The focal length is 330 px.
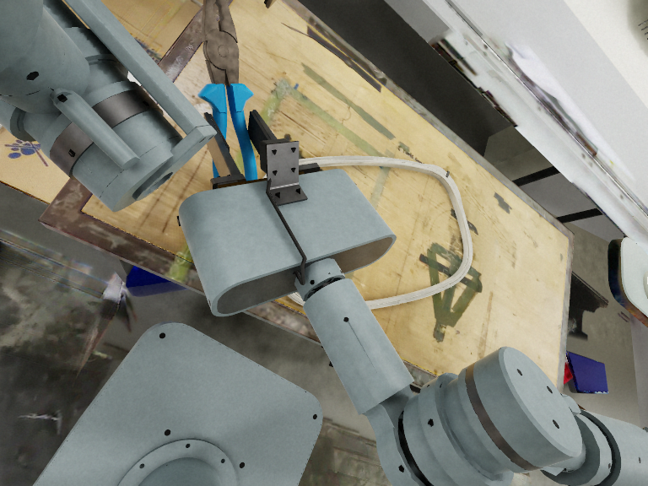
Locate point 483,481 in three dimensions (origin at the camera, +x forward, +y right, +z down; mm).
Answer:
(155, 74, 111)

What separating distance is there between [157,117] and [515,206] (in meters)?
0.673

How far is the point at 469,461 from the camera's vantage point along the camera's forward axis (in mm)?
157

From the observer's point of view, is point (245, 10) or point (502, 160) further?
point (502, 160)

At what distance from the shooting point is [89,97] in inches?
6.99

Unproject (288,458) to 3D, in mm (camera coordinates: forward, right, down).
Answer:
(810, -87, 525)

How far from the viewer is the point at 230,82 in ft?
1.038

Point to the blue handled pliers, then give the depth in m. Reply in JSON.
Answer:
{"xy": [224, 58], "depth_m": 0.305}

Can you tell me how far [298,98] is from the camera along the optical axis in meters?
0.470

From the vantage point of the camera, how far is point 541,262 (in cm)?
67.8

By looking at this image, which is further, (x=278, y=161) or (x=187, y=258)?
(x=187, y=258)

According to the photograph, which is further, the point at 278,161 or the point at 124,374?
the point at 124,374

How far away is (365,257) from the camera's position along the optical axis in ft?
0.938

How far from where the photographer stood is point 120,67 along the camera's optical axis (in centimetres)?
20.7

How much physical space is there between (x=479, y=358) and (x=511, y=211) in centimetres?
30.0

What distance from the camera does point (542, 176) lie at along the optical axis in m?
1.264

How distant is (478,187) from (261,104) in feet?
1.393

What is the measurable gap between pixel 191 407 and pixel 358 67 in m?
0.757
